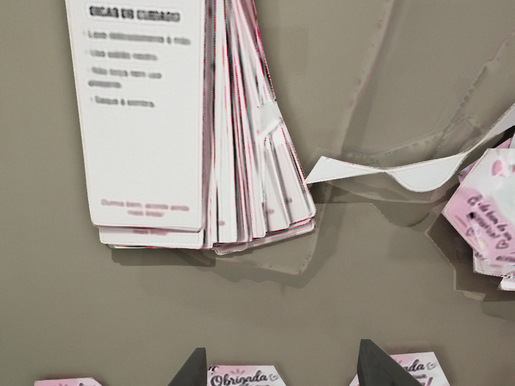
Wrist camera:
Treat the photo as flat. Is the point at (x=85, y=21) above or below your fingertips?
above

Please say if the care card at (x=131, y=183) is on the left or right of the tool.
left

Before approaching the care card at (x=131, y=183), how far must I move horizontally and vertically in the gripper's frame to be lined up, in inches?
left 2.1, up 1.8

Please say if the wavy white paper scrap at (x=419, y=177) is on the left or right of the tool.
right

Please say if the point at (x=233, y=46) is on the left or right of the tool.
left

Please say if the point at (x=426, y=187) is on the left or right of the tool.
right

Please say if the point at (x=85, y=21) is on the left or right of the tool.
left

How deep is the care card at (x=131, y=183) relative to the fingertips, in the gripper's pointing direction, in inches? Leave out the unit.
1.4

